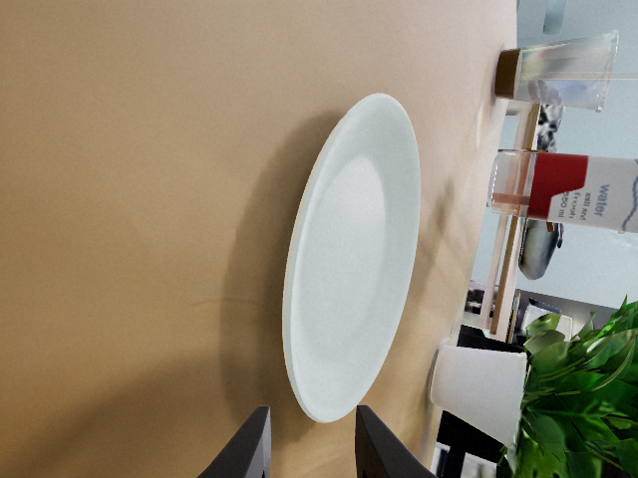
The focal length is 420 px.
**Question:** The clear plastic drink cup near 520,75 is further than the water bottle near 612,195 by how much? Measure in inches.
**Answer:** about 7.3 inches

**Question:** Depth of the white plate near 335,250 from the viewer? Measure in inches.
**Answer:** about 7.6 inches

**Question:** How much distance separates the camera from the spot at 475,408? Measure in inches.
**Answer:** about 17.5 inches

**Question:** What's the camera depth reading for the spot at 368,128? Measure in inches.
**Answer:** about 7.4 inches

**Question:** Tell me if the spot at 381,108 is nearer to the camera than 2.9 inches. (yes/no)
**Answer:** no

